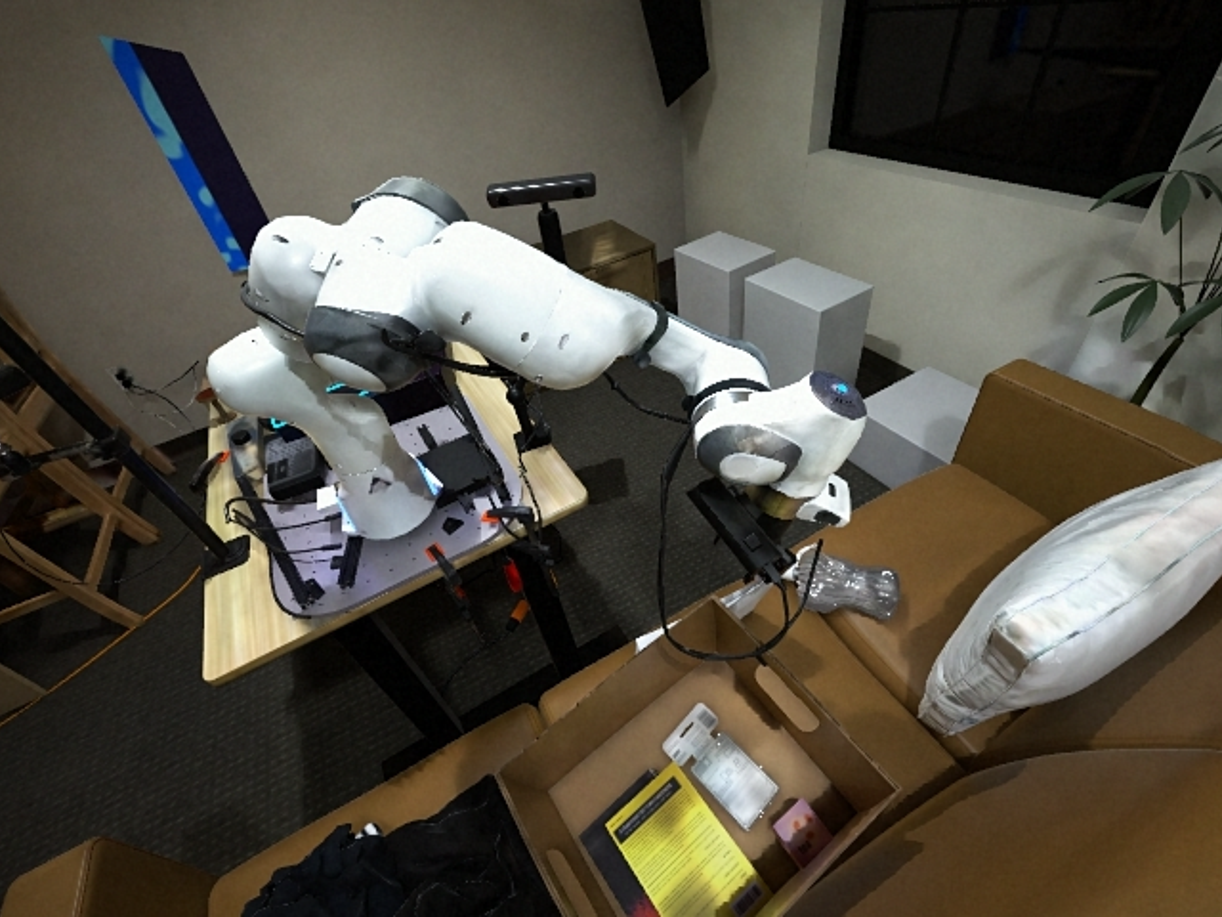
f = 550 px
**For a 200mm opening, is the blister pack seen at column 722, row 751 narrow enough? Answer in JSON.**
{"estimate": true}

**Determine whether the potted plant or the blister pack seen at column 722, row 751 is closer to the camera. Answer in JSON.**
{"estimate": "blister pack"}

**Checking: how far is the potted plant seen at column 1177, row 197 from the blister pack seen at column 722, row 751 in mm? Answer in JSON.**
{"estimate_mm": 1402}

